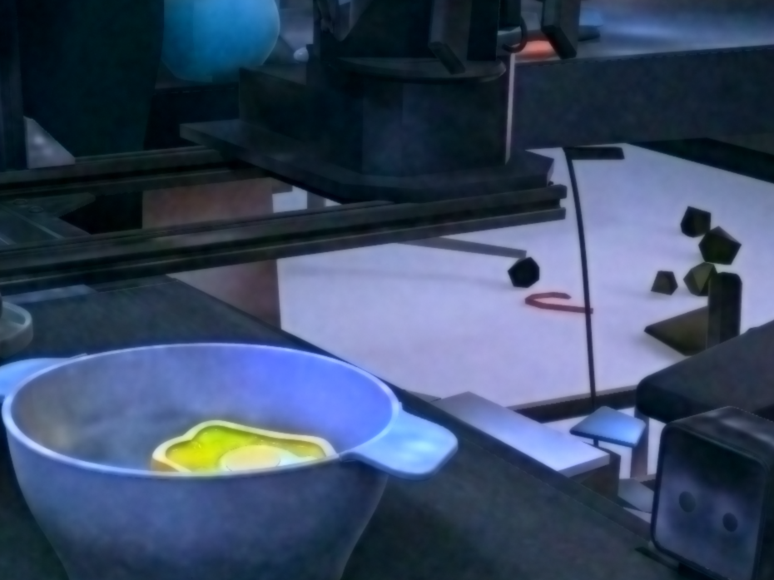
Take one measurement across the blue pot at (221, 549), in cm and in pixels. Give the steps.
Physical span ≈ 12.2 cm
Edge pixels: (25, 500), (446, 462)
Apparent span = √((446 - 25)² + (500 - 462)²) = 423 px
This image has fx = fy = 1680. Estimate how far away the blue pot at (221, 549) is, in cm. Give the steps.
Distance from the camera = focal length × physical span / apparent span = 1680 × 12.2 / 423 = 48.5 cm
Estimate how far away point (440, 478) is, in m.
0.61
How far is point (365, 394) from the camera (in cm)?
54.6
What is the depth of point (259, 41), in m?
1.36
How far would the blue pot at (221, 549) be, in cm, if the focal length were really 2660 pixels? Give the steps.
Distance from the camera = focal length × physical span / apparent span = 2660 × 12.2 / 423 = 76.7 cm
